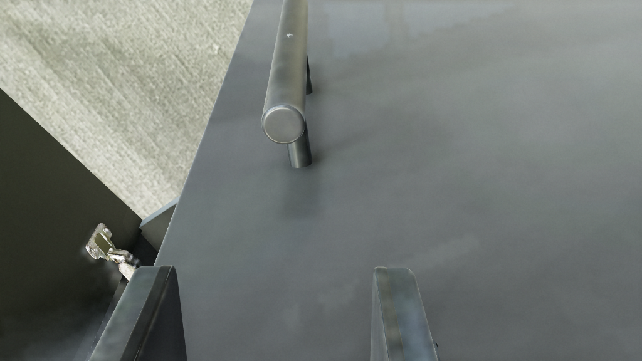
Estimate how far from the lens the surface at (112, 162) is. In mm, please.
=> 996 mm
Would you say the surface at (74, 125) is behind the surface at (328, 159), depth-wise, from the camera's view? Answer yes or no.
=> yes
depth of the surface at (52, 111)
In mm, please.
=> 966 mm
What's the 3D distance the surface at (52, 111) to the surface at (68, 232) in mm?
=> 246 mm
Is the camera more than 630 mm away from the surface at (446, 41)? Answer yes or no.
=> no
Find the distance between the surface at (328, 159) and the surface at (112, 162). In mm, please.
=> 793 mm
